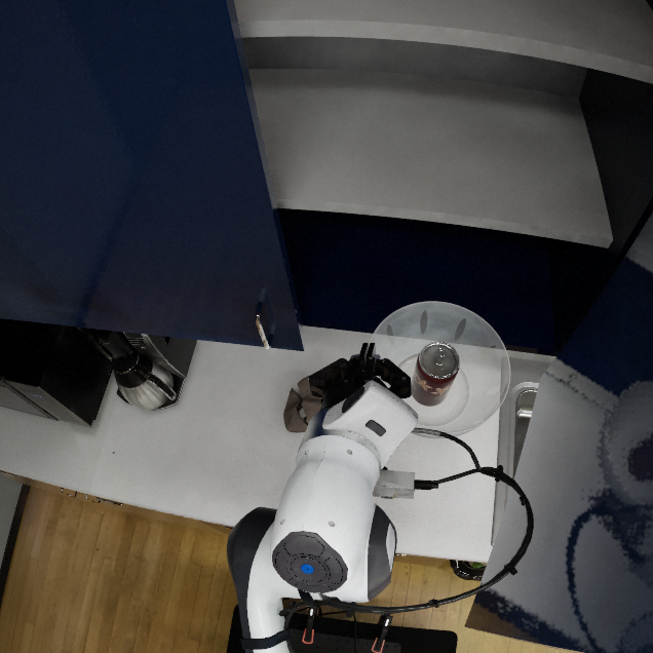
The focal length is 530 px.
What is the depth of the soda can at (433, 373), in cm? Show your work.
True size ≈ 5.4 cm
Edges: (415, 365), (452, 382)
Size in pixels = √((452 − 415)² + (382 − 365)²) = 41 px
Depth = focal length × true size ÷ size in pixels = 530 × 5.4 ÷ 41 = 69.8 cm
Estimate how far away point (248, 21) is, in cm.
40.4
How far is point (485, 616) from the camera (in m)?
0.604
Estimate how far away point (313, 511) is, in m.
0.430
